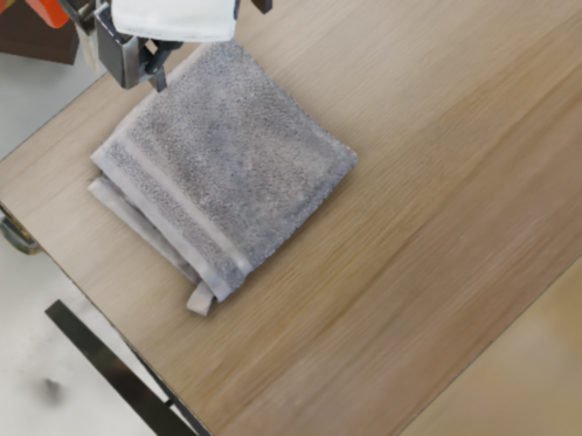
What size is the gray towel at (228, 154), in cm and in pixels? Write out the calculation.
Real span ~ 17.6 cm
Opposite edges: (144, 239), (288, 95)
Span in pixels = sqrt((288 - 144)**2 + (239 - 95)**2) = 204 px
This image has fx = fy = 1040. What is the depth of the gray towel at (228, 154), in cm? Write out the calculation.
Depth = focal length * real span / span in pixels = 1040 * 17.6 / 204 = 89.7 cm
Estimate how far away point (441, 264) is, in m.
0.880
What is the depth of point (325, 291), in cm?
87.5
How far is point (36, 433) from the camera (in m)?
1.549
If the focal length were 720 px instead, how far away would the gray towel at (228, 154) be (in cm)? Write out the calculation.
Depth = focal length * real span / span in pixels = 720 * 17.6 / 204 = 62.1 cm
